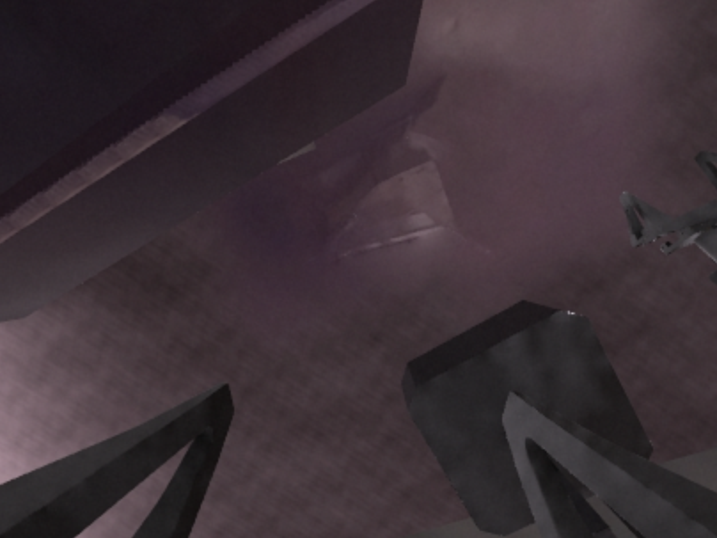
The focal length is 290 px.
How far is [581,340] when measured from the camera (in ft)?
2.772

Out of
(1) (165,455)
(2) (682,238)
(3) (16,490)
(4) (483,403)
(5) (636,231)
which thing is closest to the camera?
(3) (16,490)

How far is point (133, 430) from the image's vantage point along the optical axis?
0.066 metres

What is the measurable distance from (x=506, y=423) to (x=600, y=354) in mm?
1028

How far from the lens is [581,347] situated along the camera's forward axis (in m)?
0.845

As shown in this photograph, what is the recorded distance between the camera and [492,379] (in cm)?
85.8

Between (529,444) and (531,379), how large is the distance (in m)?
0.951

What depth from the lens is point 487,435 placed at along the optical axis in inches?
33.93

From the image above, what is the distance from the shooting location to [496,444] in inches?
33.91

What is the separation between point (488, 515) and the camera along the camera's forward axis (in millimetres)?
867

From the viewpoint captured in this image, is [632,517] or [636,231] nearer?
[632,517]

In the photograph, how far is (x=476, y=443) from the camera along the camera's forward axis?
0.864m

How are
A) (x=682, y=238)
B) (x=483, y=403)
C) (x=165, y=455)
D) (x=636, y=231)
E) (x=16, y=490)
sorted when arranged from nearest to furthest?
1. (x=16, y=490)
2. (x=165, y=455)
3. (x=682, y=238)
4. (x=636, y=231)
5. (x=483, y=403)

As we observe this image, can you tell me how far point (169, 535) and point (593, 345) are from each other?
1.094 meters

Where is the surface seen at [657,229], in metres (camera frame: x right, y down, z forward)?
(0.389, -0.041, 0.384)

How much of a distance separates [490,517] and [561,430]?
1.188m

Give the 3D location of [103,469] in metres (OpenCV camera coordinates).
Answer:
(-0.049, 0.040, 0.053)

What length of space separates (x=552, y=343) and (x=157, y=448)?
102.5 centimetres

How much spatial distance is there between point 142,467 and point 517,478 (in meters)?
1.171

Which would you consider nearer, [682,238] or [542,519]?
[542,519]

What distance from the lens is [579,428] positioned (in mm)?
71

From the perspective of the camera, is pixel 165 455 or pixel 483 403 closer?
pixel 165 455

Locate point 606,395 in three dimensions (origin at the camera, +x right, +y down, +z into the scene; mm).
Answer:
(758, 404, 845)
